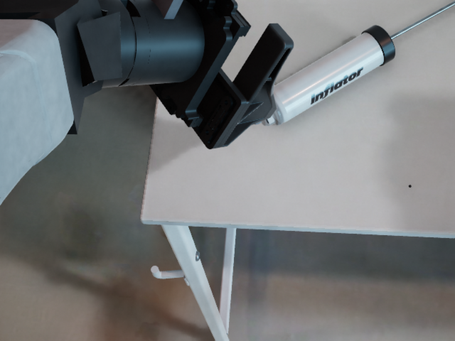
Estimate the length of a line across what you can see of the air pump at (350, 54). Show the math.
Actual span ≈ 3.4 cm
Opposite edges: (344, 44), (362, 75)
Apparent span = √((362 - 344)² + (75 - 44)²) = 36 px
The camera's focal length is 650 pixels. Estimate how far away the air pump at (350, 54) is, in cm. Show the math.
Depth = focal length × actual span / apparent span = 650 × 3.4 / 36 = 61.4 cm
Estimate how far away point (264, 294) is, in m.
1.323
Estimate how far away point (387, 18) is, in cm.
65.7
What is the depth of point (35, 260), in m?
1.396
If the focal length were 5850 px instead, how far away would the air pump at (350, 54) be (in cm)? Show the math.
Depth = focal length × actual span / apparent span = 5850 × 3.4 / 36 = 552.5 cm
